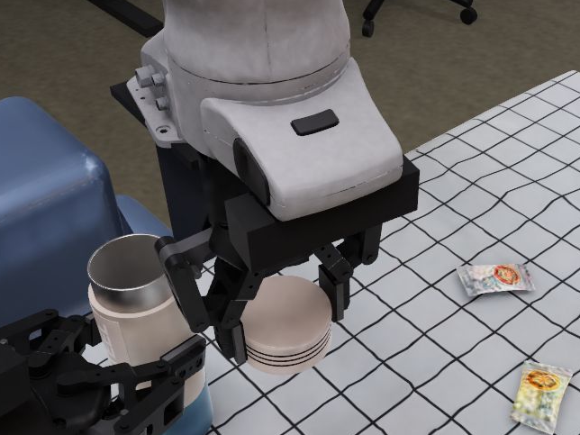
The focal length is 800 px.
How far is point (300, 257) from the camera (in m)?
0.476
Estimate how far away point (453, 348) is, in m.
0.676
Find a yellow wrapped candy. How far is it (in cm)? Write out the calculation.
Location: (534, 399)
Endpoints: (519, 388), (561, 402)
Apparent span = √((561 - 519)² + (402 - 388)²) = 44 px
Real span ≈ 3.3 cm
Distance from the camera = focal length × real span / apparent span = 800 × 3.3 / 44 = 60.0 cm
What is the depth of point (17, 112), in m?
0.899
